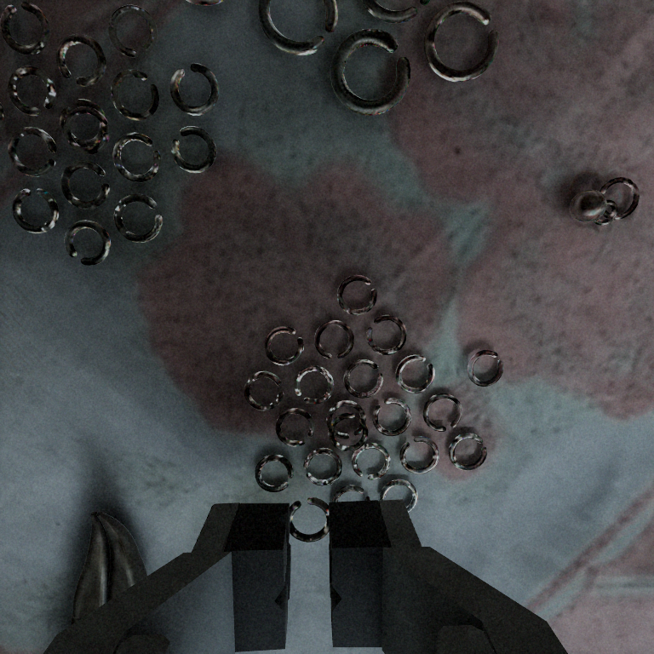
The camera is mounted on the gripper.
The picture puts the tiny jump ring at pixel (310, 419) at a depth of 3.9 inches.
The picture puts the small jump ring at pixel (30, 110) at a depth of 3.4 inches.
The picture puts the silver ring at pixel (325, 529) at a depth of 3.4 inches.
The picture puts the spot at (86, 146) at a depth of 3.5 inches.
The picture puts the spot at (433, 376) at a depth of 3.8 inches.
